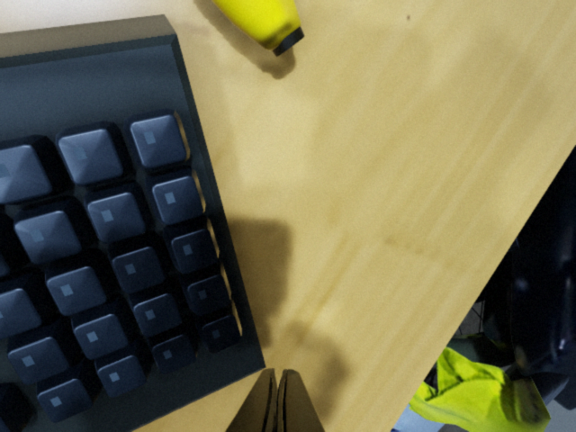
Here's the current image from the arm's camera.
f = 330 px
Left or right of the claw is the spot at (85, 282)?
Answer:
The answer is left.
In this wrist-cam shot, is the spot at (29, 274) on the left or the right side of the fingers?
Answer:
That's left.
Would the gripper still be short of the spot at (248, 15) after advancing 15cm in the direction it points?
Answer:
No.
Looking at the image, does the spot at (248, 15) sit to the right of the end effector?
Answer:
No.
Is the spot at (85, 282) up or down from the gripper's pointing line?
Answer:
Shift up.
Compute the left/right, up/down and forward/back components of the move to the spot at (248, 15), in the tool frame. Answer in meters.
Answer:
Move 0.011m left, 0.106m up and 0.063m forward.
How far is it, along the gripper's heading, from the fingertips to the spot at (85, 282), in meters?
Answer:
About 0.023m along the axis.
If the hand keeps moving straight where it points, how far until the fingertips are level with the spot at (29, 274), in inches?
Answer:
0.9in.
